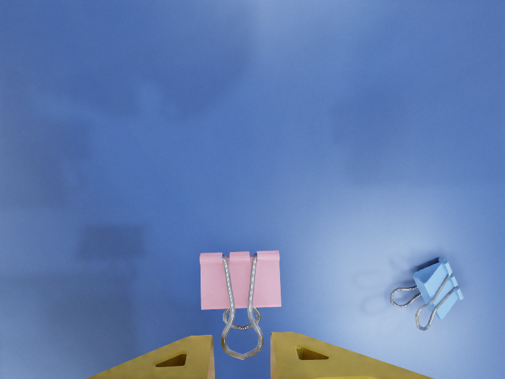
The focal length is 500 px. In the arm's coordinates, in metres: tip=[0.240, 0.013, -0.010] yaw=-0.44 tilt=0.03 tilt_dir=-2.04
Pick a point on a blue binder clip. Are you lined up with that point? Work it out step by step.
Blue binder clip: pixel (435, 291)
Spot straight below the gripper: (239, 225)
Gap right in the picture ≈ 0.053 m
Gap up in the picture ≈ -0.018 m
Picture right, in the arm's axes = (cos(yaw), sin(yaw)) = (cos(-0.44), sin(-0.44)) = (0.905, -0.426)
Picture up, in the arm's axes = (-sin(yaw), cos(yaw)) = (0.426, 0.905)
Move = gap right × picture right + gap up × picture up = 0.053 × (0.905, -0.426) + (-0.018) × (0.426, 0.905) = (0.040, -0.039) m
Target = tip + move = (0.240, 0.013) + (0.040, -0.039) = (0.280, -0.026) m
Distance to move = √(0.040² + (-0.039)²) = 0.056 m
Lined up (within 0.02 m)? 0.056 ≥ 0.02, so no
